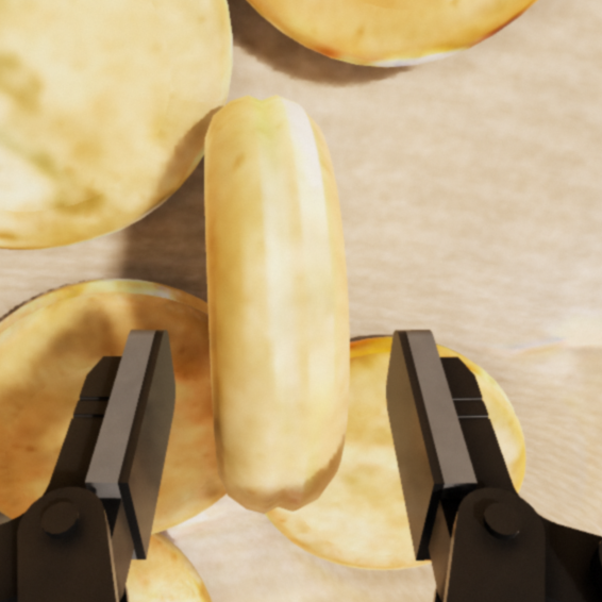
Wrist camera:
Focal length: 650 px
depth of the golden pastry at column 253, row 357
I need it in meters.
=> The golden pastry at column 253, row 357 sits 0.111m from the camera.
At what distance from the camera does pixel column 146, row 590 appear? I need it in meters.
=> Pixel column 146, row 590 sits 0.227m from the camera.
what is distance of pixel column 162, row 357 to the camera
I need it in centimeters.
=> The camera is separated from pixel column 162, row 357 by 12.4cm.
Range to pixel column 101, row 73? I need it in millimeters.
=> In camera coordinates, pixel column 101, row 73 has a depth of 137mm.
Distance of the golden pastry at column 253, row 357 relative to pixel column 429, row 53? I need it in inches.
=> The estimated distance from the golden pastry at column 253, row 357 to pixel column 429, row 53 is 3.4in.
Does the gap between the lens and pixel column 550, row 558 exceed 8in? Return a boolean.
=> false
